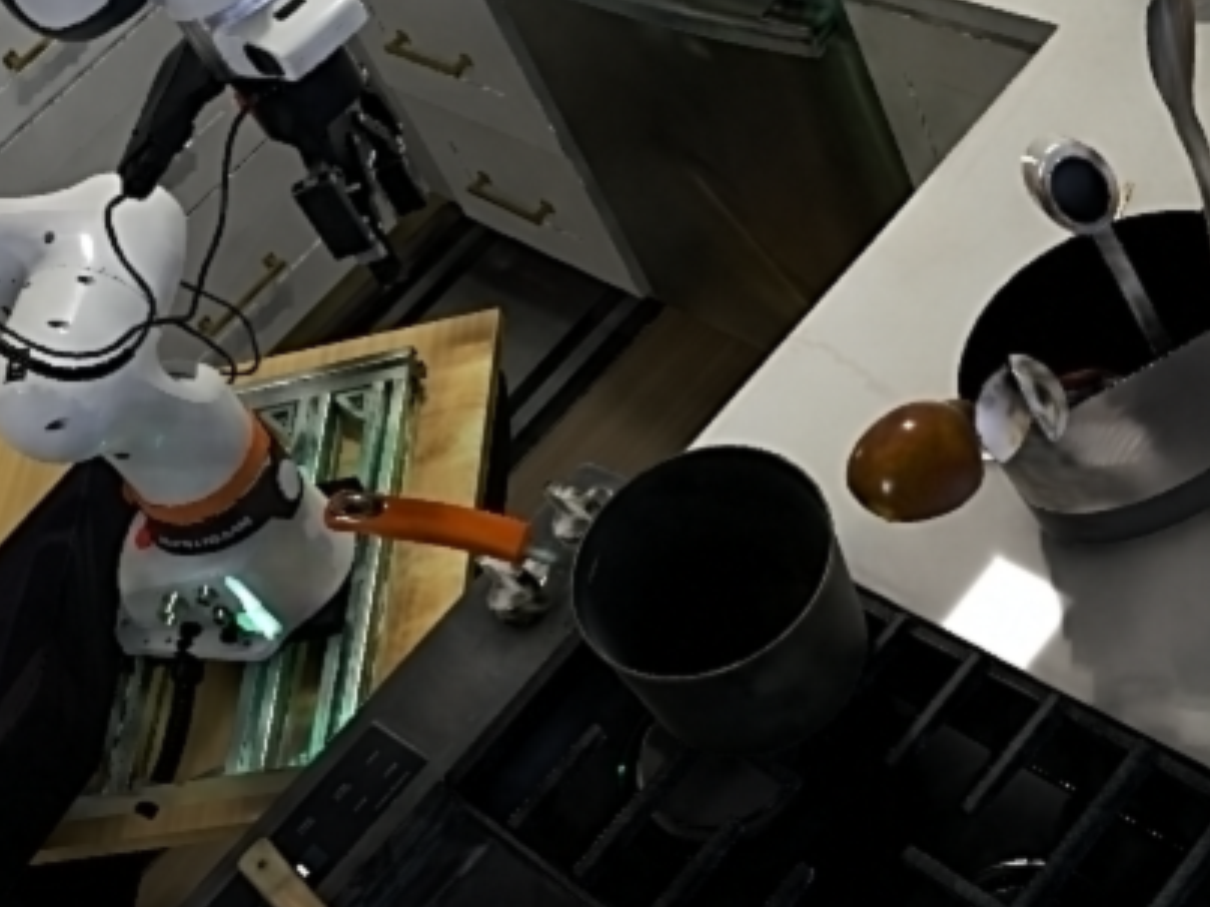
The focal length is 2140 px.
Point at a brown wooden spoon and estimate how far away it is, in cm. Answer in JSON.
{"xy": [917, 442], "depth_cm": 118.6}
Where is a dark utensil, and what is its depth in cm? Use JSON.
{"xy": [1166, 67], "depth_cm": 125.2}
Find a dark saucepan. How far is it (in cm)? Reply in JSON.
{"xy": [710, 626], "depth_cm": 140.2}
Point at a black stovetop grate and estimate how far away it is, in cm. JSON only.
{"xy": [1031, 902], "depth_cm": 118.4}
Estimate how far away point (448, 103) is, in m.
2.82
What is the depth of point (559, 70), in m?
2.52
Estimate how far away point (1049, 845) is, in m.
1.26
